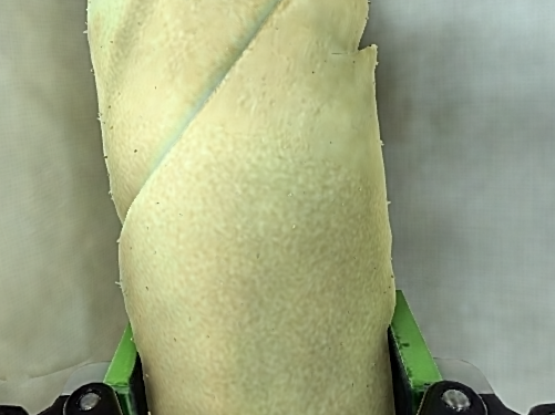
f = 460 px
At what distance from the camera does the yellow rolled towel located at (x=189, y=110) appear? 4.0 inches
From the camera, how far is the spot at pixel (x=445, y=315)? 7.6 inches
From the camera, how far is the spot at pixel (x=285, y=226)? 4.1 inches
Say whether the spot at pixel (x=260, y=350) sits closer to the lens than the spot at pixel (x=491, y=206) does. yes
am i right that the spot at pixel (x=69, y=238) is further from camera than the spot at pixel (x=225, y=349) yes
is the camera less than 2.4 inches away from the spot at pixel (x=244, y=55) no
